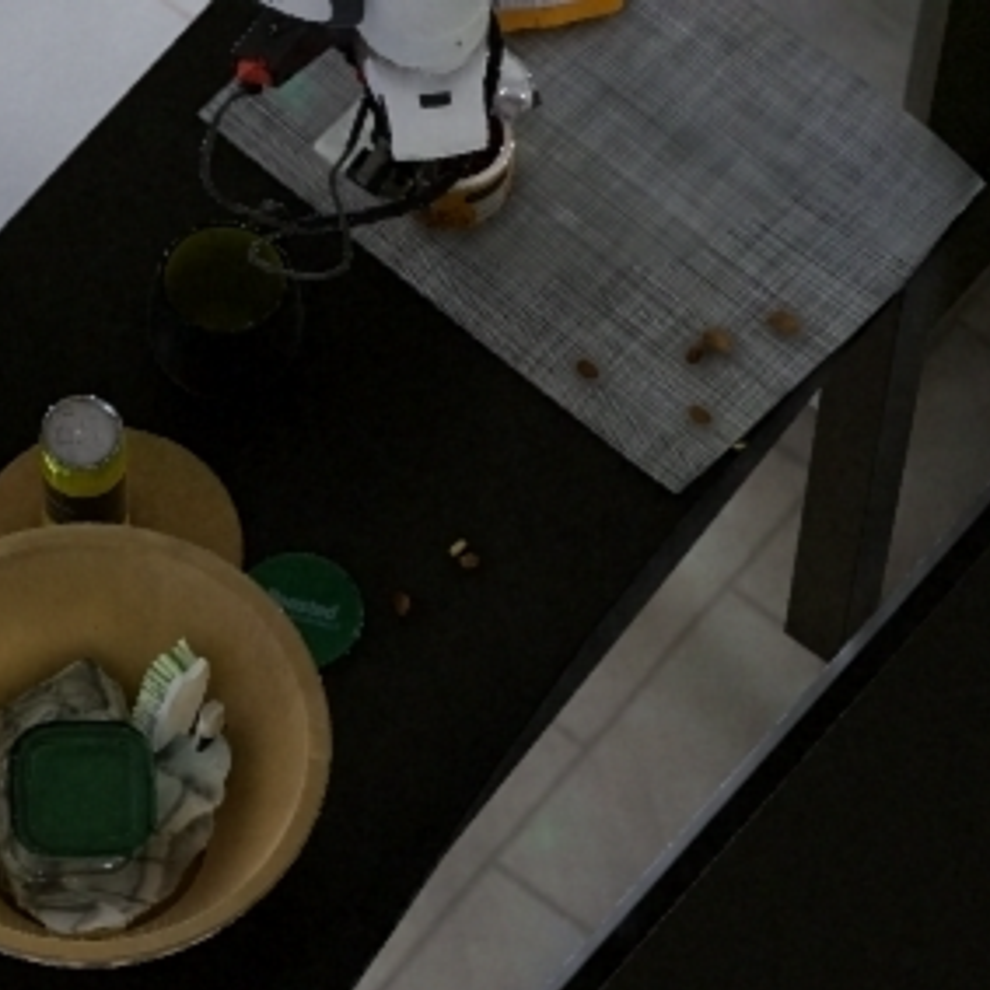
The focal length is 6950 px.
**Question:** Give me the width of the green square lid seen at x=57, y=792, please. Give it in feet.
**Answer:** The span of the green square lid seen at x=57, y=792 from edge to edge is 0.3 ft.

